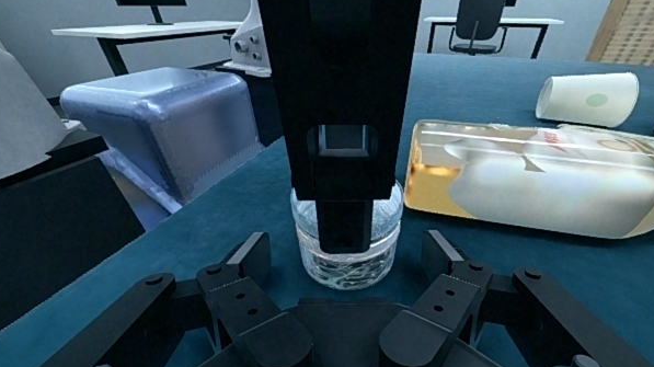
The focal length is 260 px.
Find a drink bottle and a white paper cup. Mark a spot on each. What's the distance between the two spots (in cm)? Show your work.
Drink bottle: pixel (490, 190), depth ≈ 16.3 cm
White paper cup: pixel (587, 96), depth ≈ 31.7 cm
Offset across the image ≈ 23.1 cm
Depth offset = 31.7 - 16.3 = 15.4 cm
Distance = √(offset across the image² + depth offset²) = √(23.1² + 15.4²) = 27.8 cm
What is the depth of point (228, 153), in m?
0.468
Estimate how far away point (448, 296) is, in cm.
7.6
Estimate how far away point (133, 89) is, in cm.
37.4
